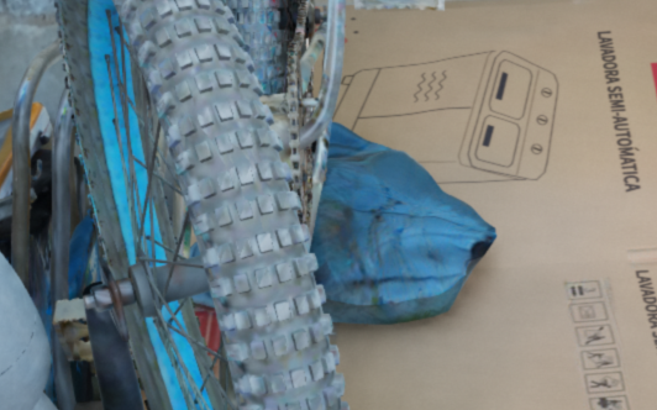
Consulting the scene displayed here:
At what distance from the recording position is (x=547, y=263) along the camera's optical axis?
7.409 ft

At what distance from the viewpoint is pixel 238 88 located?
2.986 ft

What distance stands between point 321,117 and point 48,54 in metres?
0.809

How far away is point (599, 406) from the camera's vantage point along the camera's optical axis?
200.4 centimetres

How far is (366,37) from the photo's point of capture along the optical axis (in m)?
2.771

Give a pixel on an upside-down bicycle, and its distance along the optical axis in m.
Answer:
(263, 221), 0.888 m

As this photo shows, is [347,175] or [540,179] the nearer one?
[347,175]

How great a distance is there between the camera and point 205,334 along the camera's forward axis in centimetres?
218.4

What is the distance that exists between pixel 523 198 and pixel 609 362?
0.370 metres

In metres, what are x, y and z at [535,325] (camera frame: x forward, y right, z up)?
(2.152, 0.258, -0.150)

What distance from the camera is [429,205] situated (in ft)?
7.349

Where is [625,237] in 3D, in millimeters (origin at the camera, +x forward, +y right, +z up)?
(2287, 394, -43)

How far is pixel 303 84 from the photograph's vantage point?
1741 mm

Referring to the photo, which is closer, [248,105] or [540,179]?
[248,105]

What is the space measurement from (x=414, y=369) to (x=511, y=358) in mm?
120

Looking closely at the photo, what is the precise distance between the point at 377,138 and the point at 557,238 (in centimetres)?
36.7

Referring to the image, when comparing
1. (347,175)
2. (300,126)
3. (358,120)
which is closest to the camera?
(300,126)

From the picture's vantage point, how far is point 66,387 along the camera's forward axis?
2336 mm
